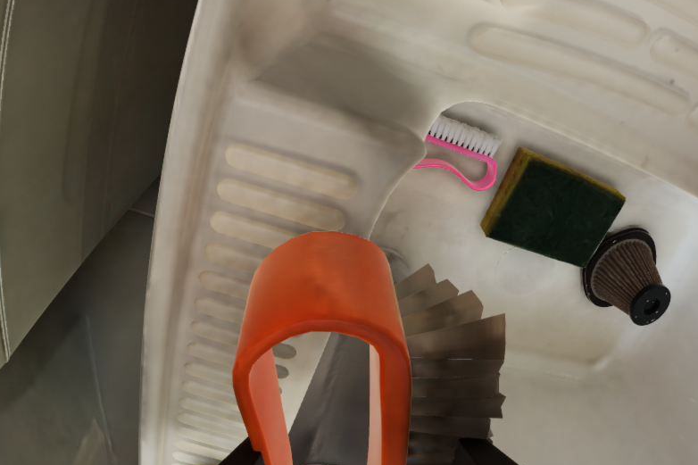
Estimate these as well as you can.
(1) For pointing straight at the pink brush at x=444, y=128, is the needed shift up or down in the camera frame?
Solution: Up.
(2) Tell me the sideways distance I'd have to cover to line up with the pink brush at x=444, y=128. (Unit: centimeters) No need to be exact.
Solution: Right: 7 centimetres.
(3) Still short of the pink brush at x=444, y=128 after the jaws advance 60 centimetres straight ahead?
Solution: Nope.
